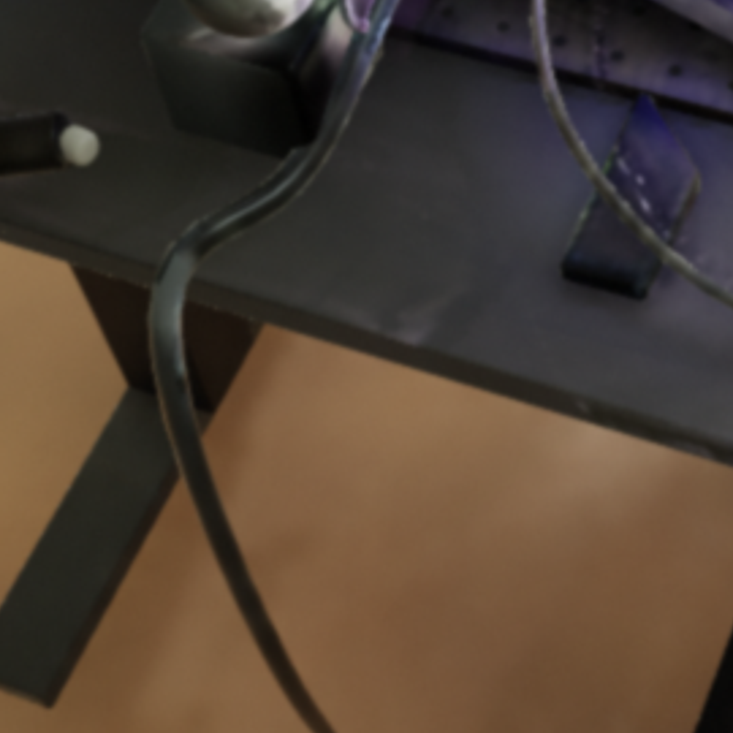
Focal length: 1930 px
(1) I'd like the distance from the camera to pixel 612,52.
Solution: 31.1 in
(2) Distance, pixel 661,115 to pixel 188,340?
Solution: 28.6 in
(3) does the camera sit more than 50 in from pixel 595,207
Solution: no
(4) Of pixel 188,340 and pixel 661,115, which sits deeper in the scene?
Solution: pixel 188,340
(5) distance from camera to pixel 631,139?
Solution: 30.1 in
